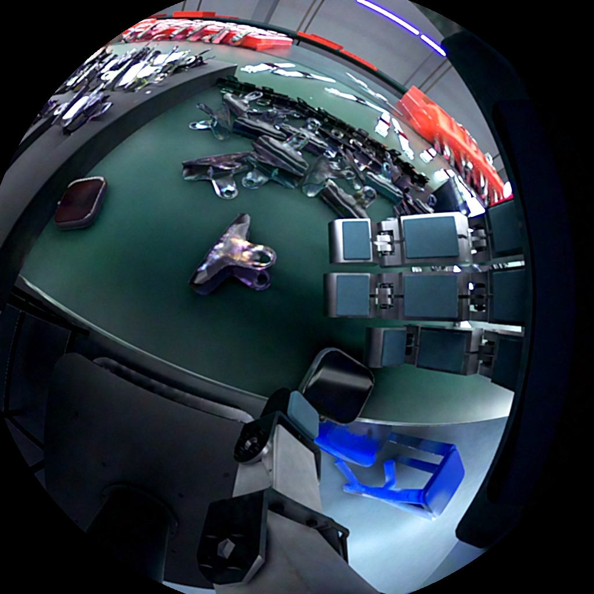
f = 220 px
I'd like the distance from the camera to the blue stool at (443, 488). Its depth is about 46.1cm.
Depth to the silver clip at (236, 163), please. Roughly 12.5cm from the viewpoint.
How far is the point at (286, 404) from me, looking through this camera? The depth is 9.2cm.
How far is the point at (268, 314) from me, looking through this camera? The depth is 12.7cm.
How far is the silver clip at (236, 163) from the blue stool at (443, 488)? Somewhere around 106.0cm.
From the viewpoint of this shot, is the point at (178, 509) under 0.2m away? no
